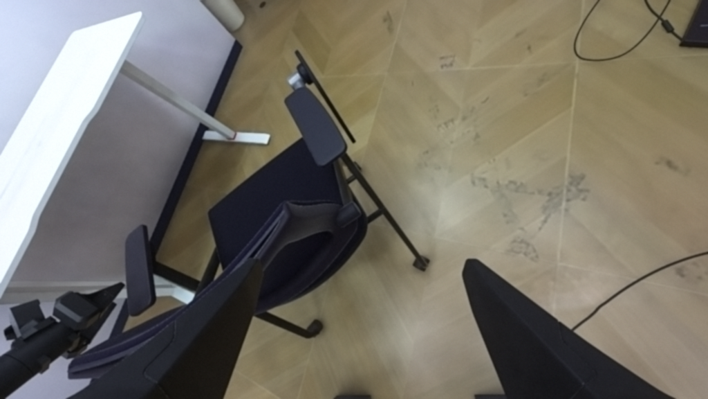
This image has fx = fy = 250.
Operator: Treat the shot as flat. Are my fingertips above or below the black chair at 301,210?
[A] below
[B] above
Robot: [A] below
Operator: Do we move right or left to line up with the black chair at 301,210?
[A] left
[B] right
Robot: [A] left
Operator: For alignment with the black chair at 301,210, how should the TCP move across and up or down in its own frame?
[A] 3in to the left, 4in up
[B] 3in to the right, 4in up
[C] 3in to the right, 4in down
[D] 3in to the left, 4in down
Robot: [D] 3in to the left, 4in down
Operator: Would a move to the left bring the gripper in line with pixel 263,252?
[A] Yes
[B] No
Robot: [A] Yes
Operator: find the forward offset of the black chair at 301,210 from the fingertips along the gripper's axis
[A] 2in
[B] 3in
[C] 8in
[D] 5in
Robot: [C] 8in
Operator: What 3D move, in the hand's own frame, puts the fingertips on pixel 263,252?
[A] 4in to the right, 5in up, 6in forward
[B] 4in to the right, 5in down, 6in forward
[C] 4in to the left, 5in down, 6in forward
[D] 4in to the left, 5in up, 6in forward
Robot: [C] 4in to the left, 5in down, 6in forward
